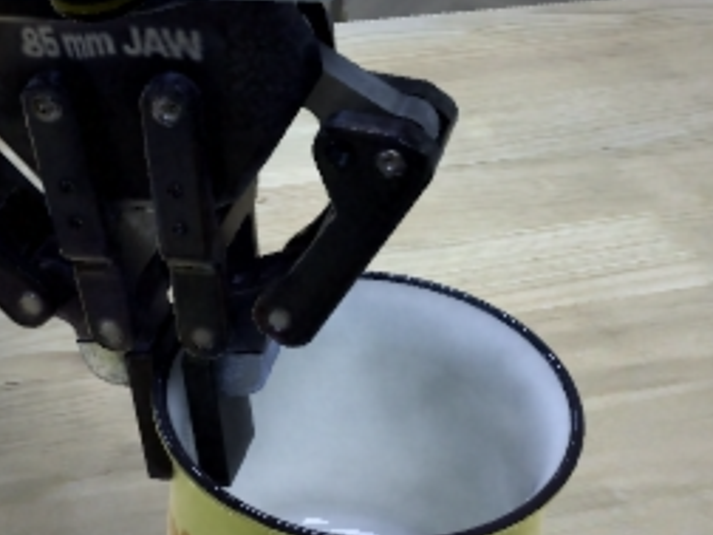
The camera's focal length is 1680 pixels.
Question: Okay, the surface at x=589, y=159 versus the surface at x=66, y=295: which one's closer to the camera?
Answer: Should be the surface at x=66, y=295.

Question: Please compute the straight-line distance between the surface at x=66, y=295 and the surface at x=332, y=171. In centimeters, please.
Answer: About 7.7 cm, straight-line.

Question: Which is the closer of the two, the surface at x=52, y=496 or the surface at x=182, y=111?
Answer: The surface at x=182, y=111 is nearer the lens.

